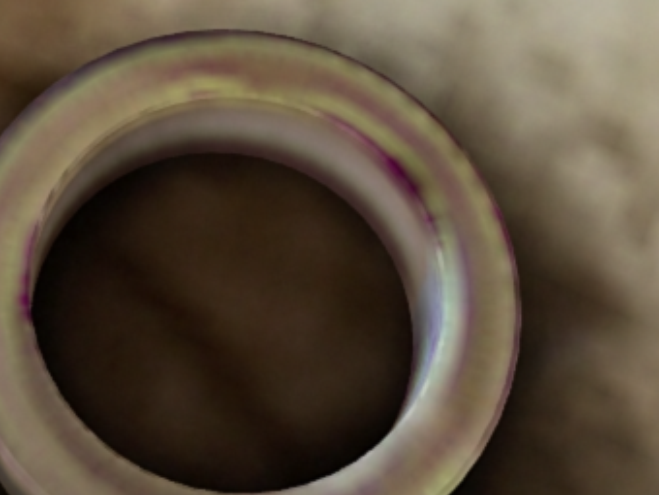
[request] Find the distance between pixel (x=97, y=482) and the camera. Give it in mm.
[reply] 145
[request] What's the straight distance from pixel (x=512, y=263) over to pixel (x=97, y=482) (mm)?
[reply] 41
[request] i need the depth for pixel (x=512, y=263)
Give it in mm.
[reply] 157
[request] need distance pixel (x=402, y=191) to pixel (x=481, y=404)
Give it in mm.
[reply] 21
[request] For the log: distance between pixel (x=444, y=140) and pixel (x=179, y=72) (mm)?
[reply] 24
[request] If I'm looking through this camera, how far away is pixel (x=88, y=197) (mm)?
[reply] 166
